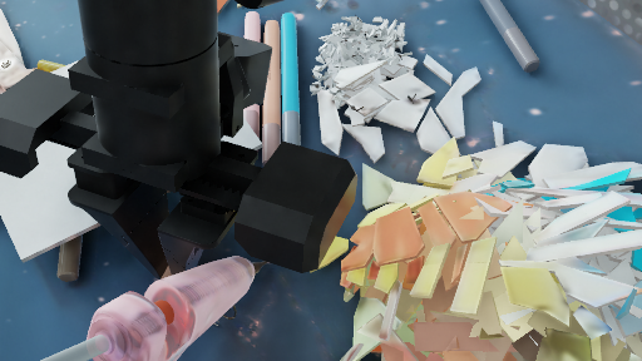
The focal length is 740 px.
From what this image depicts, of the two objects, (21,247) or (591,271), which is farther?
(21,247)

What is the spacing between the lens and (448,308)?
35.7cm

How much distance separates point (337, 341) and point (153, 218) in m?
0.119

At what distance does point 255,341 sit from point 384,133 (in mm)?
160

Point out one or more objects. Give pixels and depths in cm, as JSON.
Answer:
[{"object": "white scrap", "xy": [489, 161], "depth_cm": 43.2}, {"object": "pink glue gun", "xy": [147, 319], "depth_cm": 31.3}]

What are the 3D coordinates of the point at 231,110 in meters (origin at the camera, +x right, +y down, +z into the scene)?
(-0.043, -0.034, 0.356)

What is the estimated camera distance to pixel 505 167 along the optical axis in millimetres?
429

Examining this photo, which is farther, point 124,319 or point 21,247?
point 21,247

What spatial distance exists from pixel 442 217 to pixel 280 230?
0.096m

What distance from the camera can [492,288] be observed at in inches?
13.87

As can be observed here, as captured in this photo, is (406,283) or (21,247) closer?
(406,283)

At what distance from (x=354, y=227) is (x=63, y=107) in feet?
0.581

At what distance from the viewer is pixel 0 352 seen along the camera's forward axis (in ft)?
1.329

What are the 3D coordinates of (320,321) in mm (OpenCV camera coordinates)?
(0, 78, 408)

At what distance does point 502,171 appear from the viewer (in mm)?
424

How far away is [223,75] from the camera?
34.9 cm

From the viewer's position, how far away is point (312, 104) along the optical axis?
1.618 feet

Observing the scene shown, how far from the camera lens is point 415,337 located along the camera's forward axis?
14.04 inches
